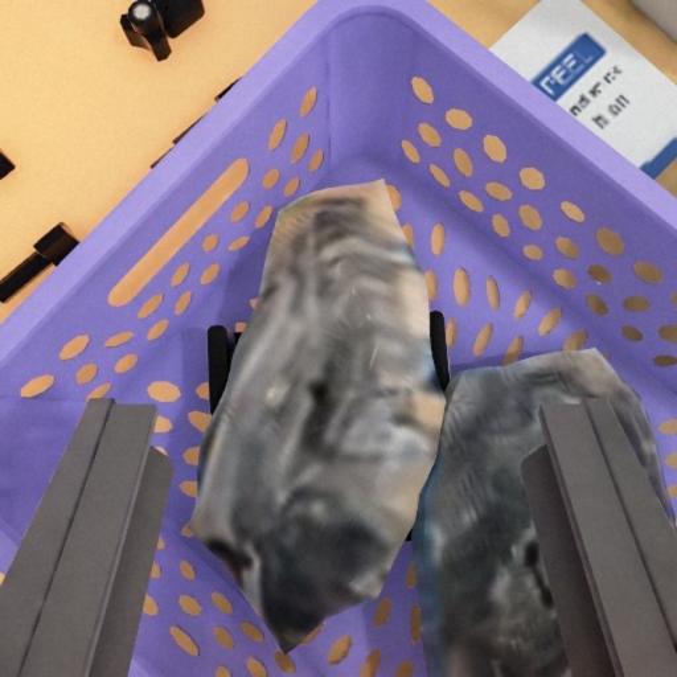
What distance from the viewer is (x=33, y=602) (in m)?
0.085

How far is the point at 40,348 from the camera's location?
0.169 m

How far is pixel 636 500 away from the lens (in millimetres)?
97

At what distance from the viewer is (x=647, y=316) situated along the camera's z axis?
0.655 feet

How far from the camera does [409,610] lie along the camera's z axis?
0.209 m

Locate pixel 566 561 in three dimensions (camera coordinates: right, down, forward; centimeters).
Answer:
(3.8, 3.7, 10.5)

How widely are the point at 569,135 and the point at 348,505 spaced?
4.52 inches

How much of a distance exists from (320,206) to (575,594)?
132mm

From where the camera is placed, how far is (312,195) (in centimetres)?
20.1

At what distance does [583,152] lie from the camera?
0.168 metres

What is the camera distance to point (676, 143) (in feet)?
0.769

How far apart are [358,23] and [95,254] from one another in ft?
0.318

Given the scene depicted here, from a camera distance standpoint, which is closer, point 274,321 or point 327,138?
point 274,321

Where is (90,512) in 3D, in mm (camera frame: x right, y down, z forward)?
(-38, 26, 96)

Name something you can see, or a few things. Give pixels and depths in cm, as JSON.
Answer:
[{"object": "black knobbed fitting", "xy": [146, 33], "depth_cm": 22.9}]

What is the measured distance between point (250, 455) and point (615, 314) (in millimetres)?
127

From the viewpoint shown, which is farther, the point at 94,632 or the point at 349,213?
the point at 349,213

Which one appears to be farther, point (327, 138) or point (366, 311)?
point (327, 138)
